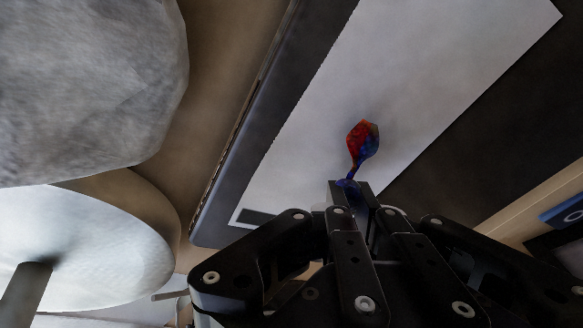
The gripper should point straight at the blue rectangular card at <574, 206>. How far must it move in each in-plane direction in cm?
Pointing the fingers straight at the blue rectangular card at <574, 206> calls for a shift of 23.4 cm to the right and 4.8 cm down.
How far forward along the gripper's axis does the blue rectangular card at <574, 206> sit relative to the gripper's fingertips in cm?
Looking down the gripper's axis, the fingertips are behind the blue rectangular card at <574, 206> by 8.3 cm.
